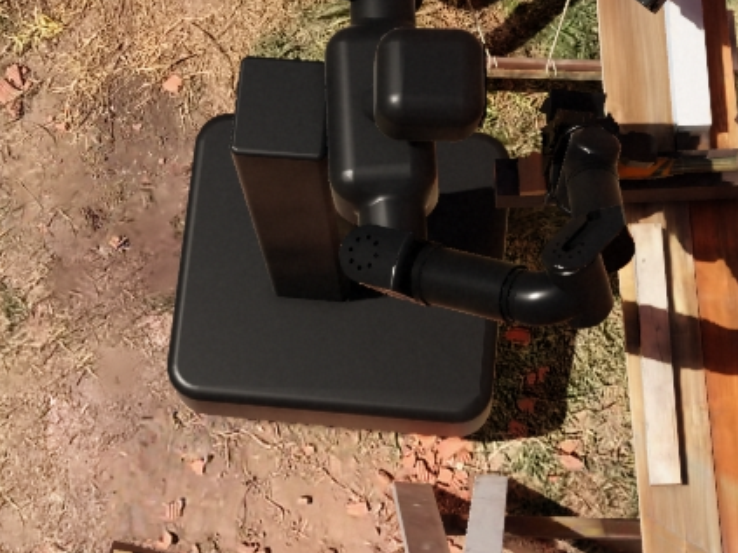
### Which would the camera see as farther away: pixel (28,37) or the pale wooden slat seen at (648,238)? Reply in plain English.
Pixel (28,37), I'd say.

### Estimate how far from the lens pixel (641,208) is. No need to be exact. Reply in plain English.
317 centimetres or so.

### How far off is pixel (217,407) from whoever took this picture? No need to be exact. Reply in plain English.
Depth: 359 centimetres.

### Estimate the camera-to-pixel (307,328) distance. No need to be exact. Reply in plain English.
It's roughly 356 centimetres from the lens.

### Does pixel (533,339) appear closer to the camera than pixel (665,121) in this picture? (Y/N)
N

